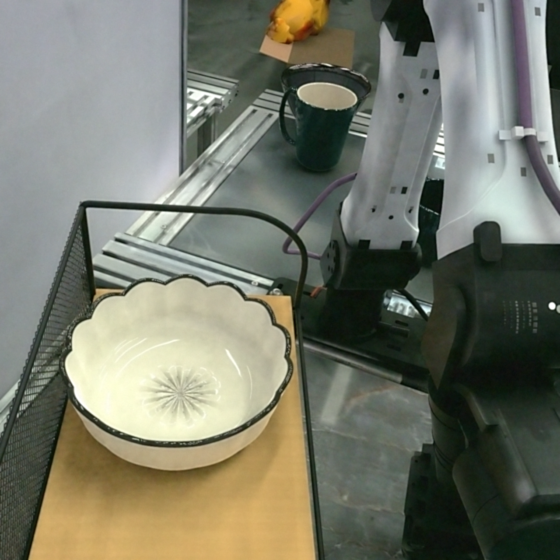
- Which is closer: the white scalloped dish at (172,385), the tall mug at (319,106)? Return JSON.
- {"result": "white scalloped dish"}
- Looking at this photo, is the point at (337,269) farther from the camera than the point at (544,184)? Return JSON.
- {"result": true}
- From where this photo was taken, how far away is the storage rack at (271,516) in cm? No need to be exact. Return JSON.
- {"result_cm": 37}
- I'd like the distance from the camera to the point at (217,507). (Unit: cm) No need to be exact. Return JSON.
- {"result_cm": 37}
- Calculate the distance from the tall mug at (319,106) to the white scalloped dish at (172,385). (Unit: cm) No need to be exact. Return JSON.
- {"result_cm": 66}
